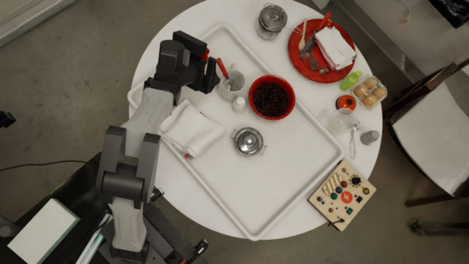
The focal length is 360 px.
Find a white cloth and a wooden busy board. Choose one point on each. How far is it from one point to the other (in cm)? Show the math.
White cloth: pixel (199, 129), depth ≈ 118.1 cm
Wooden busy board: pixel (334, 200), depth ≈ 118.5 cm
Offset across the image ≈ 50.5 cm
Depth offset = 118.5 - 118.1 = 0.4 cm
Straight-line distance = √(offset across the image² + depth offset²) = √(50.5² + 0.4²) = 50.5 cm
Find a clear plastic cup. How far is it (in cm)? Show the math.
Pixel: (339, 125)
Edges: (338, 109), (339, 134)
Size in pixels = √((339 - 338)² + (134 - 109)²) = 25 px
Real size ≈ 8.8 cm
Distance = focal length × real size / size in pixels = 360 × 8.8 / 25 = 126.7 cm
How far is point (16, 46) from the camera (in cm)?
195.9
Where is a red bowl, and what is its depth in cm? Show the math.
Pixel: (291, 96)
Edges: (255, 80), (288, 114)
Size in pixels = √((288 - 255)² + (114 - 80)²) = 47 px
Real size ≈ 16.2 cm
Distance = focal length × real size / size in pixels = 360 × 16.2 / 47 = 124.1 cm
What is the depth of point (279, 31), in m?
1.264
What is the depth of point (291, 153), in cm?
123.0
